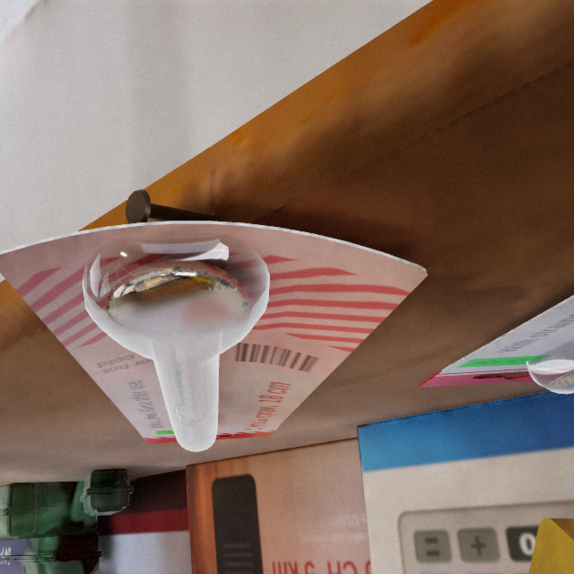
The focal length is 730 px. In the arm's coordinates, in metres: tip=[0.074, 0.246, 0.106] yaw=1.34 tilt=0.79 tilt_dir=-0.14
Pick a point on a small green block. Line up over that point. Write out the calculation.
Small green block: pixel (116, 485)
Where the gripper would land: (240, 317)
Error right in the picture: about -0.090 m
Error up in the picture: about -0.354 m
Picture right, in the arm's axes = (cos(yaw), sin(yaw)) = (cos(1.34), sin(1.34)) = (0.229, 0.973)
Picture up, in the arm's axes = (-sin(yaw), cos(yaw)) = (-0.973, 0.229)
Move = error right * picture right + error up * picture up = -0.090 * (0.229, 0.973) + (-0.354) * (-0.973, 0.229) = (0.324, -0.169) m
Target = tip + move = (0.074, 0.246) + (0.324, -0.169) = (0.398, 0.077) m
Length of the move = sqrt(0.324^2 + (-0.169)^2) = 0.365 m
Lined up already (within 0.02 m)? 0.365 >= 0.02, so no
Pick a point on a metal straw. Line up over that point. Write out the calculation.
Metal straw: pixel (173, 301)
Where the gripper would land: (240, 317)
Error right in the picture: about -0.009 m
Error up in the picture: about 0.008 m
Picture right, in the arm's axes = (cos(yaw), sin(yaw)) = (cos(1.34), sin(1.34)) = (0.229, 0.973)
Picture up, in the arm's axes = (-sin(yaw), cos(yaw)) = (-0.973, 0.229)
Move = error right * picture right + error up * picture up = -0.009 * (0.229, 0.973) + 0.008 * (-0.973, 0.229) = (-0.010, -0.007) m
Target = tip + move = (0.074, 0.246) + (-0.010, -0.007) = (0.064, 0.239) m
Length of the move = sqrt((-0.010)^2 + (-0.007)^2) = 0.012 m
Lined up already (within 0.02 m)? 0.012 < 0.02, so yes
